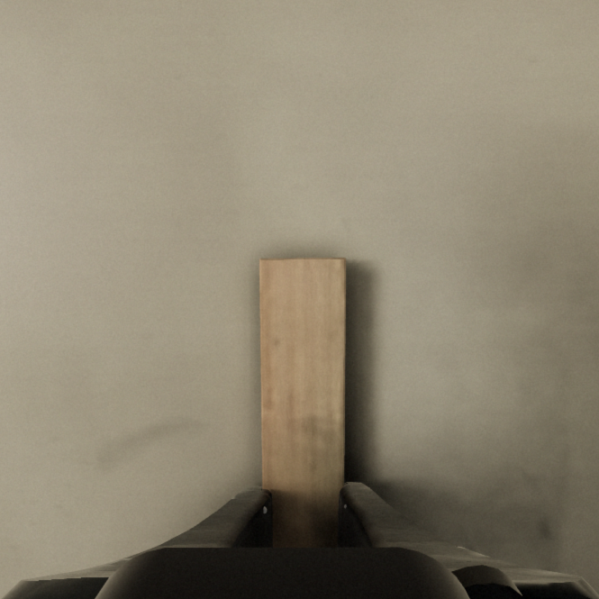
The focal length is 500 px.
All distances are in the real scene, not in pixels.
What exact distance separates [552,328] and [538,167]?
36 millimetres

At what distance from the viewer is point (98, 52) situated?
0.366 ft

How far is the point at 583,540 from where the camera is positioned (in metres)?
0.12

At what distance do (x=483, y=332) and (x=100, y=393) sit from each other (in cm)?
9.0

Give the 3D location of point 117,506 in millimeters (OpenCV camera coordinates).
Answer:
(-44, 50, 118)

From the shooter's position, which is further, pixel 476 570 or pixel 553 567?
pixel 553 567

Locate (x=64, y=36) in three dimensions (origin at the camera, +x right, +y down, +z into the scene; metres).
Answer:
(-0.050, -0.055, 0.111)

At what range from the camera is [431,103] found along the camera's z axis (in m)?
0.11

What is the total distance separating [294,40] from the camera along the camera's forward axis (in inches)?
4.37

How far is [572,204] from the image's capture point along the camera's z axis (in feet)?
0.37

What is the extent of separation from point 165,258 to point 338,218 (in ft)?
0.13

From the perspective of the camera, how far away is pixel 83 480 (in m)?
0.12

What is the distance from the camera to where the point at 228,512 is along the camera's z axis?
0.293 feet

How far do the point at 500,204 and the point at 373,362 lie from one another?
0.148 ft

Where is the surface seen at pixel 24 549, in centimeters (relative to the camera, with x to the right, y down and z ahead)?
(-6.7, 6.1, 11.8)

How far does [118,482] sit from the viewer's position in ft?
0.39

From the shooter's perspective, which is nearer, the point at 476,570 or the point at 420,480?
the point at 476,570

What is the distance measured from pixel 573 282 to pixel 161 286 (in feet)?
0.31

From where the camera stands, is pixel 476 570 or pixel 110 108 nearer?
pixel 476 570

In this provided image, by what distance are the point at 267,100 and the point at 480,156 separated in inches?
1.89

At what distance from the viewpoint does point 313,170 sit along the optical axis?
0.370 ft
